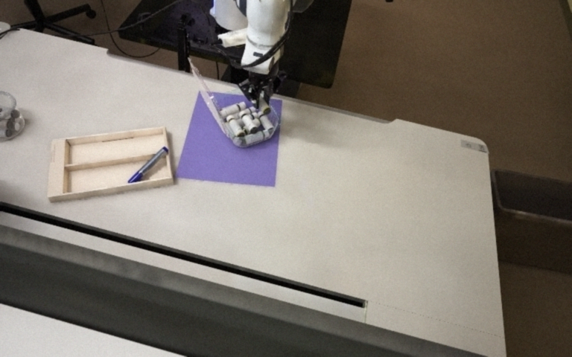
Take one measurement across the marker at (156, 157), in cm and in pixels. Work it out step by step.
True size ≈ 9.3 cm
Opposite edges: (140, 173), (166, 148)
Size in the image = sqrt((166 - 140)^2 + (173 - 148)^2) = 36 px
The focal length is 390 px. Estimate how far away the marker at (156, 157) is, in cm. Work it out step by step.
Distance from the camera = focal length * true size / size in the image = 390 * 9.3 / 36 = 100.8 cm
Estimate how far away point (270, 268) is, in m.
0.891
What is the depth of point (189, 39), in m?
1.243
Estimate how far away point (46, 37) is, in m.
1.267
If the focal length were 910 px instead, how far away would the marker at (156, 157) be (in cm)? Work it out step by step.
Distance from the camera = focal length * true size / size in the image = 910 * 9.3 / 36 = 235.1 cm
